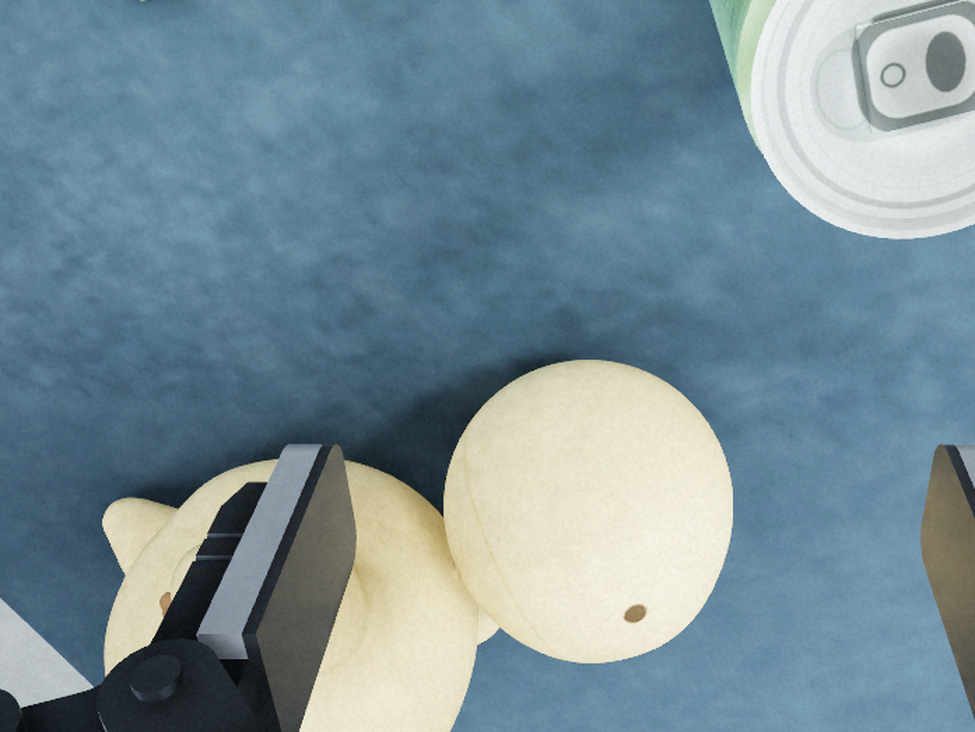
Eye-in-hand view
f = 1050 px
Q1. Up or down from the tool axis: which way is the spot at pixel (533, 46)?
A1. It's up.

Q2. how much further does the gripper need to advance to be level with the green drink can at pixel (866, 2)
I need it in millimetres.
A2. 32 millimetres more.

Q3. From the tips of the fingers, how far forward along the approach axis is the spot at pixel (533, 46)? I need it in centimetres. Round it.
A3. 17 centimetres forward.

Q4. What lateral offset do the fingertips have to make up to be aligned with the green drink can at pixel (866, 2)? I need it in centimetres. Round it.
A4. Looks like 3 centimetres right.

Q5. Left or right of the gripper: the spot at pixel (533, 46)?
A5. Pretty sure it's left.

